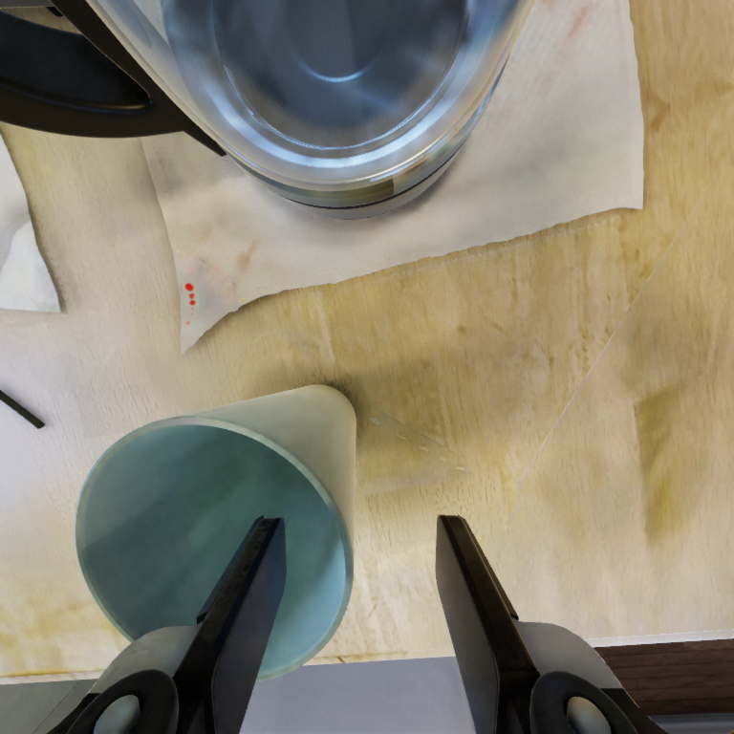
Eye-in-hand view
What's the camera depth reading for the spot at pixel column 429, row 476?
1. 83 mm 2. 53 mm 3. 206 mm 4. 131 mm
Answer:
3
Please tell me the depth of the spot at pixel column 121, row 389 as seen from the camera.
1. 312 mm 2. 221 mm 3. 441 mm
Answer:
2
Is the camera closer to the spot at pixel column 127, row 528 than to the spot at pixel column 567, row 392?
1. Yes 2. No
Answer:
1
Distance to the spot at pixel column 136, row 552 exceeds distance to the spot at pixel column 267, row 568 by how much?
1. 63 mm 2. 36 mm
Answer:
2
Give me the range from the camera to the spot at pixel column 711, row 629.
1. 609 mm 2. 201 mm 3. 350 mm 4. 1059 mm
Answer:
2
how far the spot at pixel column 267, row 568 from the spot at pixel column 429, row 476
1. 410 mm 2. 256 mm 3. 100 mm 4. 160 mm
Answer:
4
